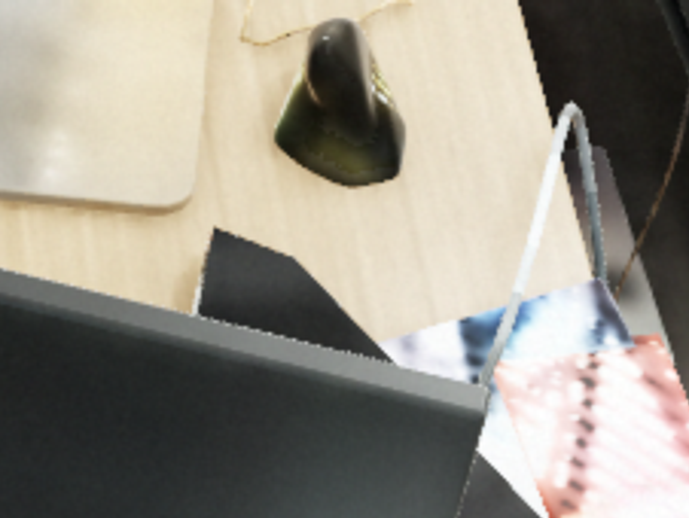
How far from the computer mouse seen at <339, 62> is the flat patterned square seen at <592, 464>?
28 centimetres
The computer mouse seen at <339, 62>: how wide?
6 centimetres
